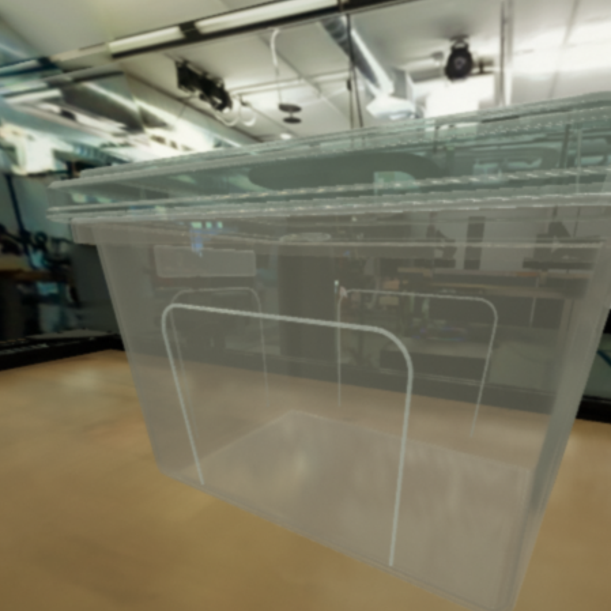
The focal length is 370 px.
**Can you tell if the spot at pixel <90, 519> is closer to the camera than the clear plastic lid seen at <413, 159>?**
No.

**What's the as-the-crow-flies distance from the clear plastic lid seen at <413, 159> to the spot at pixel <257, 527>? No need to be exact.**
About 0.18 m.

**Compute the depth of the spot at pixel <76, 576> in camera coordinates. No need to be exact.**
About 0.16 m.

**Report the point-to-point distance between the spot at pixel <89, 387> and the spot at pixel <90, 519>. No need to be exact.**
About 0.26 m.

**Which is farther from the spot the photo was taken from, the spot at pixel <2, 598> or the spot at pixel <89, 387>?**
The spot at pixel <89, 387>.

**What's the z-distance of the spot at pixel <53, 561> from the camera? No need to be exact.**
About 0.17 m.

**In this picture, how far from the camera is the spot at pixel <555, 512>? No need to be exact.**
About 0.17 m.

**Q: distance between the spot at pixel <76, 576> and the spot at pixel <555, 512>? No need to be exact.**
About 0.24 m.

